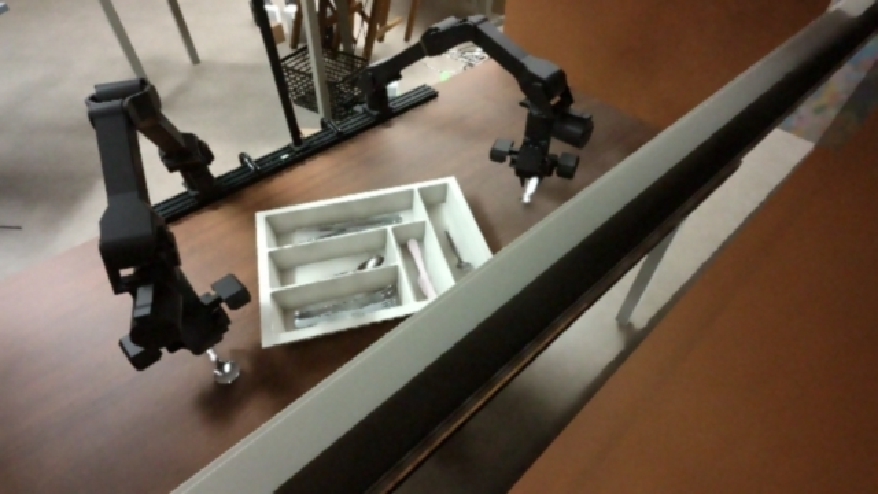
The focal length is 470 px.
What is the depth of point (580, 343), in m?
1.68
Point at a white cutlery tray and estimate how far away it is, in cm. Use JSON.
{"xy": [446, 198], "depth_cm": 106.9}
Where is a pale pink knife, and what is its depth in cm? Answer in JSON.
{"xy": [427, 286], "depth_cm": 90.5}
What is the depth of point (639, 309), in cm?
178.1
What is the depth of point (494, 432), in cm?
146.3
